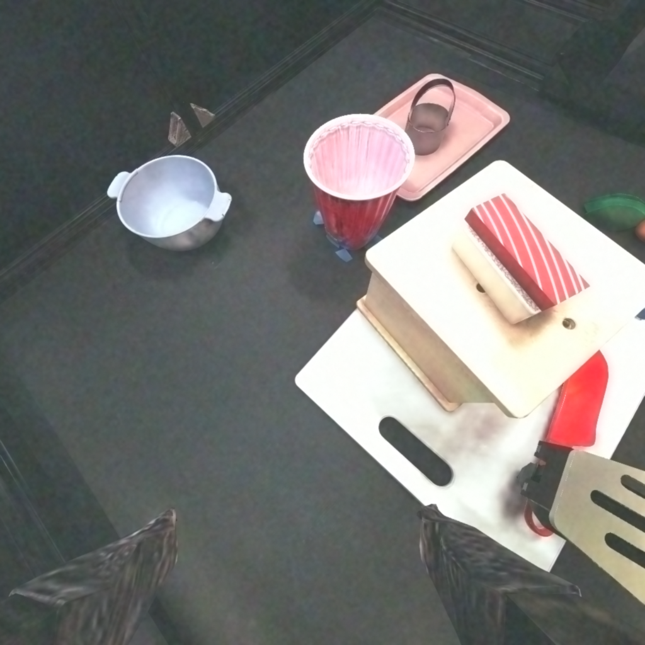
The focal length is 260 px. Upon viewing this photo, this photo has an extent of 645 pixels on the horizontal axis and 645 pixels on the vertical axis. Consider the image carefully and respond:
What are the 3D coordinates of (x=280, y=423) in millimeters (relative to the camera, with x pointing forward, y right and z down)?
(270, -44, 107)

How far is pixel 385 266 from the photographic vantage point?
0.191m

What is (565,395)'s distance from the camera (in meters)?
0.247

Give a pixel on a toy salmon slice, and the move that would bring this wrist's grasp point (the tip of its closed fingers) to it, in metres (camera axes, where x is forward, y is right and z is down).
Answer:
(518, 238), offset (0.084, 0.125, -0.104)

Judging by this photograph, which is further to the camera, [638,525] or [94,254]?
[94,254]

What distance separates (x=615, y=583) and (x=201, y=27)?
0.726m

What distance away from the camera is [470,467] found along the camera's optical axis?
9.61 inches

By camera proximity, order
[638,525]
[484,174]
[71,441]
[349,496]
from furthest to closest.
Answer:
[71,441] > [349,496] > [484,174] > [638,525]

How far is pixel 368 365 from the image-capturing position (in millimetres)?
279

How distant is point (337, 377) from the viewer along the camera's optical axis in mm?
276

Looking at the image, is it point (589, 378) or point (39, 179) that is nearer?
point (589, 378)

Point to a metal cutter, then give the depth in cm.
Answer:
[428,117], 36.6 cm

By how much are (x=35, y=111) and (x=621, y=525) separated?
0.572m

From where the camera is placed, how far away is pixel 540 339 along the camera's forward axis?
0.169 meters

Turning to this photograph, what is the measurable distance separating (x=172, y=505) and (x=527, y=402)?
319mm

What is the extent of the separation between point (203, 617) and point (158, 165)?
48.0cm

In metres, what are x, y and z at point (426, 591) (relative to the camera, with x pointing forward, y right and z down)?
(0.223, 0.090, 0.234)

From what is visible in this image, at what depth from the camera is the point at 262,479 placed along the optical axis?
0.256 m

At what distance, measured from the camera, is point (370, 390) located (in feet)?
0.887

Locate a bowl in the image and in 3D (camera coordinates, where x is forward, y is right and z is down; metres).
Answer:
(177,187), at (0.351, -0.199, -0.185)
